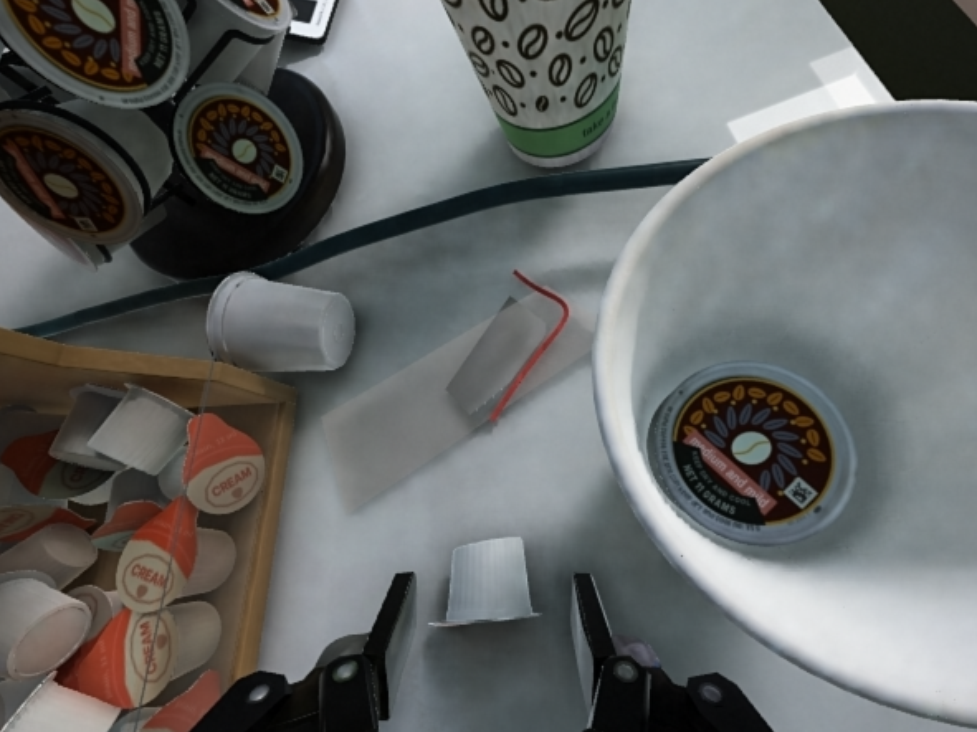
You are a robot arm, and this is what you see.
Looking at this frame, should the TCP go left to align with the white capsule at x=270, y=334?
A. Yes
B. No
=> A
Which way is the point at x=362, y=4 from the gripper, left or right?
A. left
B. right
=> A
Report the horizontal and vertical correction that brings the gripper in line with the dark cable at x=424, y=213.
A. 3 cm to the right / 14 cm up
B. 3 cm to the left / 14 cm down
C. 3 cm to the left / 14 cm up
D. 3 cm to the right / 14 cm down
=> C
How far do the arm's fingertips sit from the point at x=478, y=71?
A. 21 cm
B. 42 cm
C. 14 cm
D. 29 cm
=> A
I need the approach-axis distance from the fingertips to the white capsule at x=270, y=334.
A. 4 cm
B. 8 cm
=> A
What forward distance along the gripper's pointing direction separates the fingertips from the dark cable at x=424, y=213?
A. 6 cm
B. 3 cm
C. 2 cm
=> A
Quick one: is the point at x=154, y=519 leftward of the tool tip?
A. Yes
B. No
=> A
How far is it, along the gripper's heading, from the fingertips to the point at x=362, y=4?
A. 19 cm
B. 9 cm
C. 4 cm
D. 2 cm
=> A
